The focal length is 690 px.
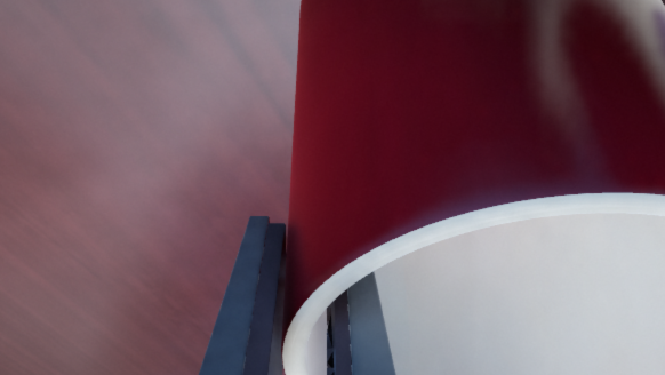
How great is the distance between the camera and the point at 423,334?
151 millimetres

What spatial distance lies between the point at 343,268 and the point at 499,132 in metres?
0.027

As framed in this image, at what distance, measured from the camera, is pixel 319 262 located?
0.096 meters

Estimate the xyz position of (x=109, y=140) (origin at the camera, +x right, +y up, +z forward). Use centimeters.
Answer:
(-11.4, 2.4, 35.2)

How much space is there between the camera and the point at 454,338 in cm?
15.2

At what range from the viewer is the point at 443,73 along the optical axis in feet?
0.325

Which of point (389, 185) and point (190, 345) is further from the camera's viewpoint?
point (190, 345)

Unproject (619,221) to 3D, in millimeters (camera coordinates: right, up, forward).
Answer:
(63, -7, 152)

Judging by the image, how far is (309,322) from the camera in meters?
0.099

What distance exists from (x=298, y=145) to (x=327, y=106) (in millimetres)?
12

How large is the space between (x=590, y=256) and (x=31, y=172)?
304 mm

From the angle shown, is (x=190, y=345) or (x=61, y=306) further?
(x=190, y=345)

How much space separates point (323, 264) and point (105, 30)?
24.8cm

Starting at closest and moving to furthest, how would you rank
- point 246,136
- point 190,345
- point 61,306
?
point 246,136 → point 61,306 → point 190,345

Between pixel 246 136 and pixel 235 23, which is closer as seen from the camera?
pixel 235 23

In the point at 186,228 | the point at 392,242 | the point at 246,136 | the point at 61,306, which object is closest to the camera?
the point at 392,242

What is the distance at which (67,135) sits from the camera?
349 mm

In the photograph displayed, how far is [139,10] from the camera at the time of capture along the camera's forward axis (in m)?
0.300

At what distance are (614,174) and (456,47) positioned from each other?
0.104ft

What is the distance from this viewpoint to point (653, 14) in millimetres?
113

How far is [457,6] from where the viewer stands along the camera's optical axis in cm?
10.8

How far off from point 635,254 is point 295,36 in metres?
0.204

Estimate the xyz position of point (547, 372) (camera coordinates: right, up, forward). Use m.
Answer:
(0.045, -0.038, 0.145)
